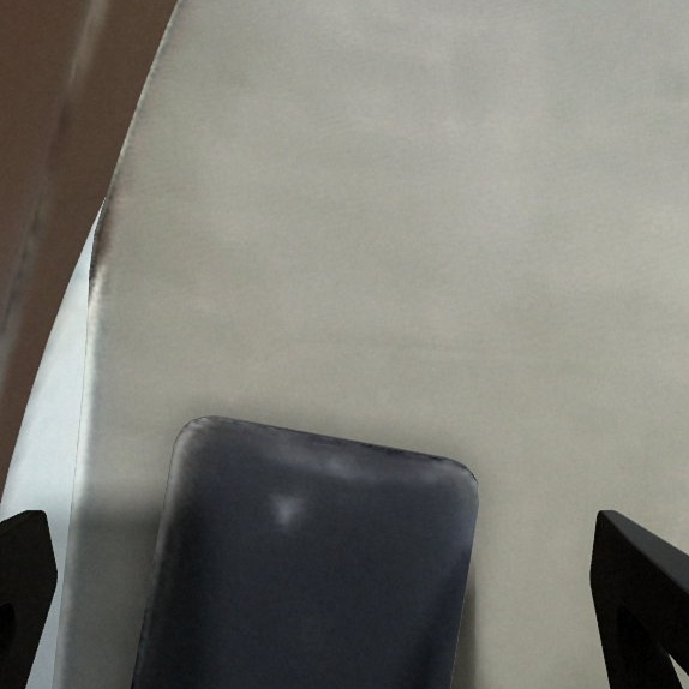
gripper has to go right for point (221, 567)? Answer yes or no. No.
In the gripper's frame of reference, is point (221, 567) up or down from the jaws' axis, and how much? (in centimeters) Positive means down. 4.1
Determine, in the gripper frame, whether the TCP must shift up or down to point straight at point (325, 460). down
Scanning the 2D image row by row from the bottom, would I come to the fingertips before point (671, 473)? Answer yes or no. Yes.
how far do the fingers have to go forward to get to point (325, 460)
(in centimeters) 5.5
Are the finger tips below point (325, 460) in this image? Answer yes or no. Yes.
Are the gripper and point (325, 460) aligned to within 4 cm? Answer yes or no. Yes.
